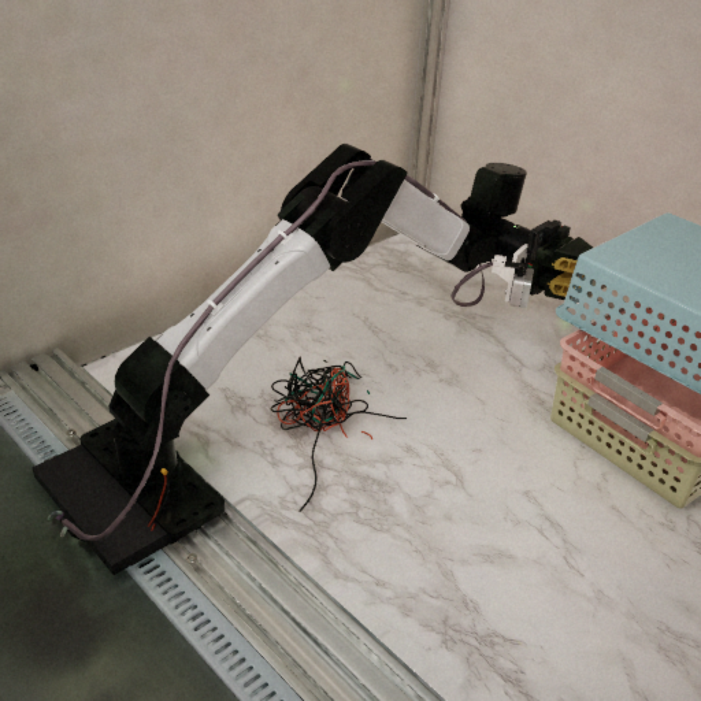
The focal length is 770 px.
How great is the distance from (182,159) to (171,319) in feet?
0.838

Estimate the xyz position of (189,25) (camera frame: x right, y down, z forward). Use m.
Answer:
(-0.210, -0.424, 1.008)

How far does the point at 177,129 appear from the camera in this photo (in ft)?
3.495

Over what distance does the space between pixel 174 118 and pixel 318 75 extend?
26.4 centimetres

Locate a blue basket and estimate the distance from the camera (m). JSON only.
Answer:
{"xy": [663, 245], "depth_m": 0.932}

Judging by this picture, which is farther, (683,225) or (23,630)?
(683,225)

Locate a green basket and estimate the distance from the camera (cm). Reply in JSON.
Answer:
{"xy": [663, 478], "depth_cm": 87.6}

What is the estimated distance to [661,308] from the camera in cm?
84.5

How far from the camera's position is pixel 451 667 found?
0.705m

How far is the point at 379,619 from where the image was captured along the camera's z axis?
0.744 m

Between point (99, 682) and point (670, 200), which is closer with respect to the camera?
point (99, 682)

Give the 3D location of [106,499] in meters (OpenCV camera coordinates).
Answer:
(-0.264, 0.161, 0.836)

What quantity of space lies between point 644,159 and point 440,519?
0.647 meters

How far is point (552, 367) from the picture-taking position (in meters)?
1.094

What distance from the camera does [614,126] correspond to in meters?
1.159

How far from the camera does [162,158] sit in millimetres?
1069

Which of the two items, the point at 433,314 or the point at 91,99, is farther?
the point at 433,314

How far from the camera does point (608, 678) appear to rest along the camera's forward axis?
703 mm

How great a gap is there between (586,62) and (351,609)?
2.840ft
